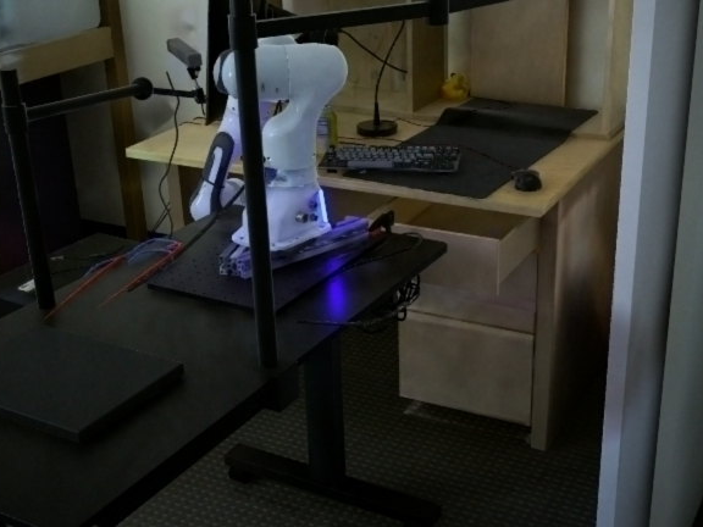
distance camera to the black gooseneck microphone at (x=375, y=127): 3.01 metres
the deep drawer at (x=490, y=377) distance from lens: 2.85 metres
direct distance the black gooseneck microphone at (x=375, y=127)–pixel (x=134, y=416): 1.54 metres
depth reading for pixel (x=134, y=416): 1.67 metres
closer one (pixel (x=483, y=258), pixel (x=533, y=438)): pixel (x=483, y=258)
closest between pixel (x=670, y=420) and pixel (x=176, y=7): pixel (x=670, y=420)
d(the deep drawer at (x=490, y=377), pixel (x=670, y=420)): 0.82 metres
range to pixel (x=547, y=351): 2.74 metres
